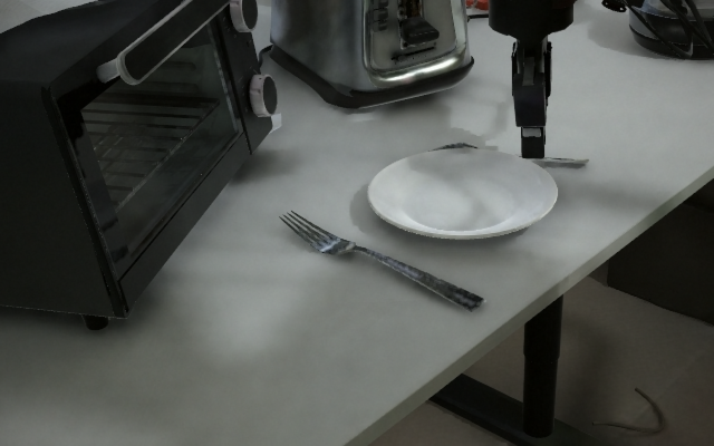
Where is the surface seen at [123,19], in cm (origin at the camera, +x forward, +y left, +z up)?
(77.8, 18.2, 15.8)

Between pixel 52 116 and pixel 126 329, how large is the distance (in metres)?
0.19

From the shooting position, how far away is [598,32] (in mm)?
1313

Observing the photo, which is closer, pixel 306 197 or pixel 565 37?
pixel 306 197

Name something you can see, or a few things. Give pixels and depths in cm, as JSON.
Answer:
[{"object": "silver fork", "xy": [453, 296], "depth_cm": 78.2}, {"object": "white plate", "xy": [404, 195], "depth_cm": 93.4}]

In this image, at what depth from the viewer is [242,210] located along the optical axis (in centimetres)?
93.4

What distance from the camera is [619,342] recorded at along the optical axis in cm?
195.4

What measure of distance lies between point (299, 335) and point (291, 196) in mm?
226

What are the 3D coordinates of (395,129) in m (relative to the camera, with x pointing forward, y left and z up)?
(1.075, -0.041, 0.100)

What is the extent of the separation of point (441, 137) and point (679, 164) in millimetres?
241

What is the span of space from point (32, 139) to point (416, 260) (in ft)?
1.07

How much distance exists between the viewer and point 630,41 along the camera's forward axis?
127.7 cm

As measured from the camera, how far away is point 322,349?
739 mm

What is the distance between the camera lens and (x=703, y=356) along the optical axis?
6.248 feet

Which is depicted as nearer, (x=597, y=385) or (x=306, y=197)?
(x=306, y=197)

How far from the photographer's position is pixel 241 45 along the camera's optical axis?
97.2 centimetres

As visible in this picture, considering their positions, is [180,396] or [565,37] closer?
[180,396]

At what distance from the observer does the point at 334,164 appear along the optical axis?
1009 millimetres
